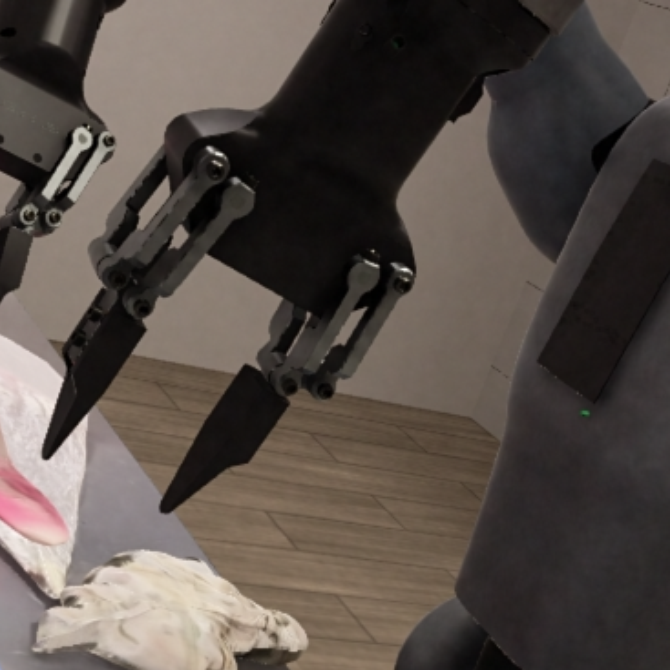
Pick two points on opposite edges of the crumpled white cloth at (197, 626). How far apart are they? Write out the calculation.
True size ≈ 17.9 cm
Edges: (62, 590), (302, 655)
Apparent size = √((302 - 62)² + (655 - 590)²) = 249 px
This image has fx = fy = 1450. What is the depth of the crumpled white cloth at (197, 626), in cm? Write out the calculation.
Depth = focal length · true size / apparent size = 1450 · 17.9 / 249 = 104.2 cm
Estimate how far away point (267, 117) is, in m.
0.443
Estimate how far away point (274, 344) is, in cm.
49.9
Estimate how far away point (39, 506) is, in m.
0.538
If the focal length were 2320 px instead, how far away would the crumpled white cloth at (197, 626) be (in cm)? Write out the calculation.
Depth = focal length · true size / apparent size = 2320 · 17.9 / 249 = 166.8 cm
